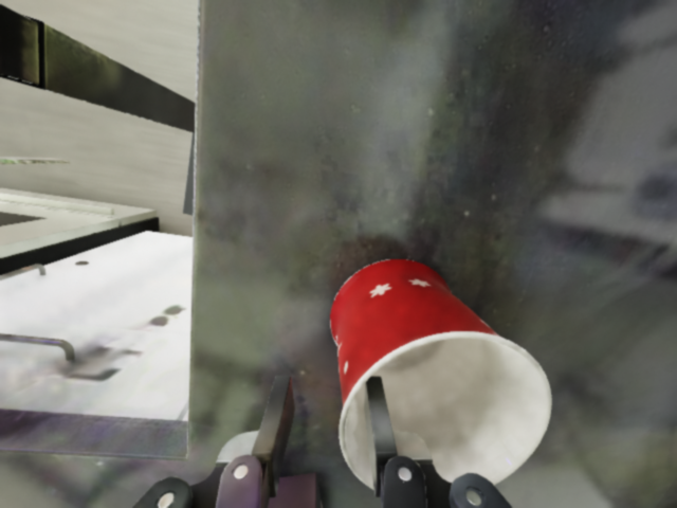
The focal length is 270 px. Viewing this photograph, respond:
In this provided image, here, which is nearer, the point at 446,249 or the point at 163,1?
the point at 446,249

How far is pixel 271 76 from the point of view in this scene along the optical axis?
0.155 m

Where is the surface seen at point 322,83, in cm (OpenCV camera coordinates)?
(-0.9, -9.9, 15.7)

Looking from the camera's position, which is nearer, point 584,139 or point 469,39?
point 469,39

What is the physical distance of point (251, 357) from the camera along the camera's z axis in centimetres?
20.6

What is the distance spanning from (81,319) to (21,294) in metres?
0.143

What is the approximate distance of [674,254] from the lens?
204 millimetres

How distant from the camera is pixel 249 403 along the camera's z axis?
21.8cm

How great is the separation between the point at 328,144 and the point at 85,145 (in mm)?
1178

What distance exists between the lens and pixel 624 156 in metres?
0.181

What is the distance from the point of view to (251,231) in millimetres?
179

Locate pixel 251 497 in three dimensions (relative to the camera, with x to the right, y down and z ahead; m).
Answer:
(-0.024, 0.068, 0.076)

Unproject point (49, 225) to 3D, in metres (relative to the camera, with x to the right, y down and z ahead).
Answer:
(-0.675, -0.065, 0.634)

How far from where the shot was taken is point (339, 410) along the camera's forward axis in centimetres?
22.6

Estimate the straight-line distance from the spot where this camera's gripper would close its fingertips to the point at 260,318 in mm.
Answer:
88

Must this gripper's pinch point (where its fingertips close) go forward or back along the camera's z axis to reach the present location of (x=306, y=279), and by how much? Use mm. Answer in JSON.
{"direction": "forward", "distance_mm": 62}

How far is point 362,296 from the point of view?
0.164m

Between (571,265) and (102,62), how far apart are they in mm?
656

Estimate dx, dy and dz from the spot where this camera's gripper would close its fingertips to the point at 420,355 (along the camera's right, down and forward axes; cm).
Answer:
(6.6, 1.1, 7.7)

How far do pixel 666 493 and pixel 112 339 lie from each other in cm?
69.0

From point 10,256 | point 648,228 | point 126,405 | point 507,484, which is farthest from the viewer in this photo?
point 10,256

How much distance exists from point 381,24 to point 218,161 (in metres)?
0.121

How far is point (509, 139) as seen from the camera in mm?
173

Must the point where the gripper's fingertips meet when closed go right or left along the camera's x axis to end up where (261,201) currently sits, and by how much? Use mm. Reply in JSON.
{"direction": "left", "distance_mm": 45}

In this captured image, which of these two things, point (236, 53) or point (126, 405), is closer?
point (236, 53)

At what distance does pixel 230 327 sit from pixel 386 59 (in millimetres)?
201

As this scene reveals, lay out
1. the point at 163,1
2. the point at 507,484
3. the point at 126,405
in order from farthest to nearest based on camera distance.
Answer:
1. the point at 163,1
2. the point at 126,405
3. the point at 507,484
